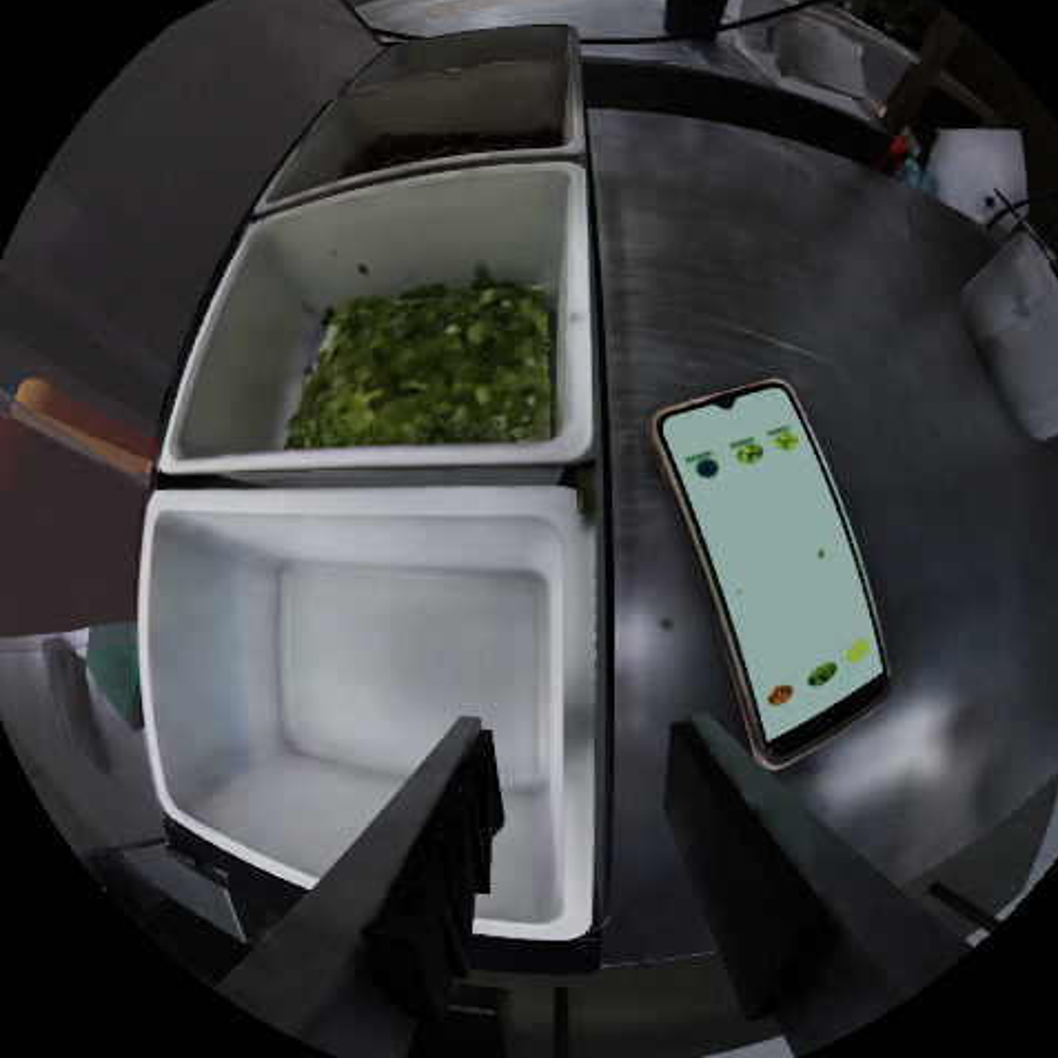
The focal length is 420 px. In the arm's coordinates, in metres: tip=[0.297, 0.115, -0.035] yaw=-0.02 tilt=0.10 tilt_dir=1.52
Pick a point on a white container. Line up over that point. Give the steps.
White container: at (522, 105)
Going straight down, the gripper lands at: (582, 754)
Offset right in the picture ≈ -0.025 m
Offset up in the picture ≈ 0.270 m
Picture right, in the arm's axes = (cos(yaw), sin(yaw)) = (cos(-0.02), sin(-0.02)) = (1.000, -0.020)
Picture up, in the arm's axes = (-sin(yaw), cos(yaw)) = (0.020, 1.000)
Move = offset right × picture right + offset up × picture up = -0.025 × (1.000, -0.020) + 0.270 × (0.020, 1.000) = (-0.020, 0.271) m
New position = tip + move = (0.297, 0.115) + (-0.020, 0.271) = (0.277, 0.386) m
Distance to move = √((-0.020)² + 0.271²) = 0.272 m
Already lined up (within 0.02 m)? 0.272 ≥ 0.02, so no
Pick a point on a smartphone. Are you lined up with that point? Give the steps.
Smartphone: at (721, 477)
Going straight down, the gripper lands at: (582, 754)
Offset right in the picture ≈ 0.061 m
Offset up in the picture ≈ 0.075 m
Picture right, in the arm's axes = (cos(yaw), sin(yaw)) = (cos(-0.02), sin(-0.02)) = (1.000, -0.020)
Picture up, in the arm's axes = (-sin(yaw), cos(yaw)) = (0.020, 1.000)
Move = offset right × picture right + offset up × picture up = 0.061 × (1.000, -0.020) + 0.075 × (0.020, 1.000) = (0.062, 0.074) m
New position = tip + move = (0.297, 0.115) + (0.062, 0.074) = (0.359, 0.189) m
Distance to move = √(0.062² + 0.074²) = 0.097 m
Lined up (within 0.02 m)? 0.097 ≥ 0.02, so no
